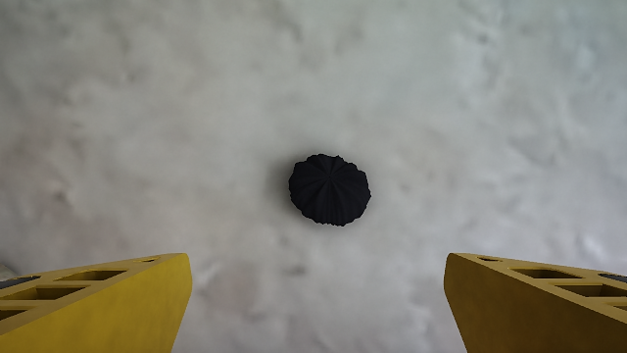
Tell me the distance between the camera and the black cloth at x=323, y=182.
7.4 in.
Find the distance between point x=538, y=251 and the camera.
8.1 in.
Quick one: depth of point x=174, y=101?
8.2 in.
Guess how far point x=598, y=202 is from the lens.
8.2 in.
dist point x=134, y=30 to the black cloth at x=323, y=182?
7.3 in.
